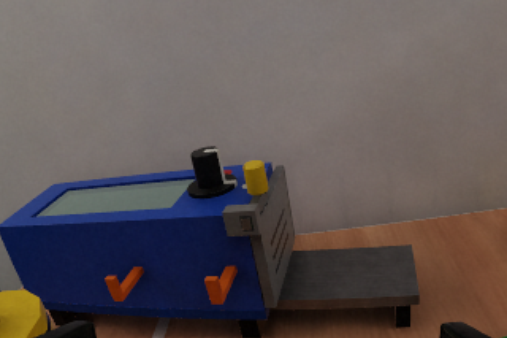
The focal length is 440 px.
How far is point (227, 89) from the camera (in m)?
0.437
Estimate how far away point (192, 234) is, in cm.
30.2
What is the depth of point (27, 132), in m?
0.452
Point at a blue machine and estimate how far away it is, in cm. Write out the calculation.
Location: (60, 246)
Edge pixels: (205, 318), (215, 147)
Size in the image = √((215 - 205)² + (318 - 147)²) = 171 px
Real size ≈ 13.4 cm
Depth = focal length × real size / size in the image = 440 × 13.4 / 171 = 34.5 cm
